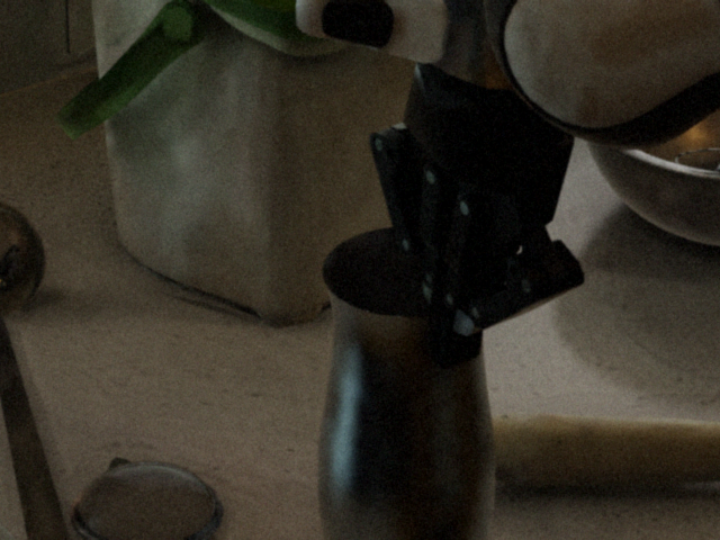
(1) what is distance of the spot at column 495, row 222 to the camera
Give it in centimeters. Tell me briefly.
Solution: Approximately 147cm.
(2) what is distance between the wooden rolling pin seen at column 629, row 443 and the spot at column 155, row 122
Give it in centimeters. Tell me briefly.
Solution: My estimate is 32cm.
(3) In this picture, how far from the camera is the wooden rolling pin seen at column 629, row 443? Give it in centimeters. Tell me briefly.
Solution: Roughly 172cm from the viewpoint.
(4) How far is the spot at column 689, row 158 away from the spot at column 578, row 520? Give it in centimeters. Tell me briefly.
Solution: Somewhere around 38cm.
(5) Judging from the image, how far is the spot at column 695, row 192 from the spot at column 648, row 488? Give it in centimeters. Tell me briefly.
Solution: Just about 21cm.
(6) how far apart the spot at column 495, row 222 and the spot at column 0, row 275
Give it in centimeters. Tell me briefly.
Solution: Roughly 49cm.
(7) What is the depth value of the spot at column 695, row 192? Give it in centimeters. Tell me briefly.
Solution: Depth: 189cm.
